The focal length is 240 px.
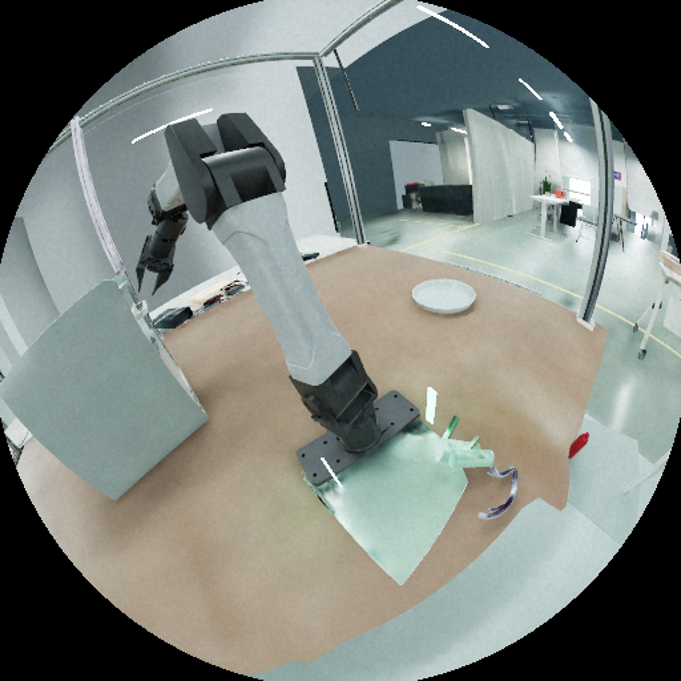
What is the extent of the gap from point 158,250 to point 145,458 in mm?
440

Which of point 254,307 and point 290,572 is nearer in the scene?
point 290,572

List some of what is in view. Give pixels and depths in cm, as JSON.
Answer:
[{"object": "plate", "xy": [436, 291], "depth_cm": 67.2}]

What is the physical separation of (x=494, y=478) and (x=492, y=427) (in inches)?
3.42

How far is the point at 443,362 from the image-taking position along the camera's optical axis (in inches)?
17.78

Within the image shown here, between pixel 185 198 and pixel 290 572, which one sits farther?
pixel 290 572

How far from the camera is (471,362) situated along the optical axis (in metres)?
0.431

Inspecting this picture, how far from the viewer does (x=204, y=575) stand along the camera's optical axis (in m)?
0.191

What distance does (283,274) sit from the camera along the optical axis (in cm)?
20.9

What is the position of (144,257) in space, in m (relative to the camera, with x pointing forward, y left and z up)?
(0.366, 0.413, 0.175)

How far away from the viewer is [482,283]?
2.180ft

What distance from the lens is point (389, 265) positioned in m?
0.928

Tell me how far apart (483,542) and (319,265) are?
1146mm

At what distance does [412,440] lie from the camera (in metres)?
0.335

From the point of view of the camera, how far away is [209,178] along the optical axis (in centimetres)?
14.4

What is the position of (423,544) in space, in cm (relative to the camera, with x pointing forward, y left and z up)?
(20.7, -10.2, -25.1)

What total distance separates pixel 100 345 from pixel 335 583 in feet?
1.631

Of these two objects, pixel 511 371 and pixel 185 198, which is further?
pixel 511 371
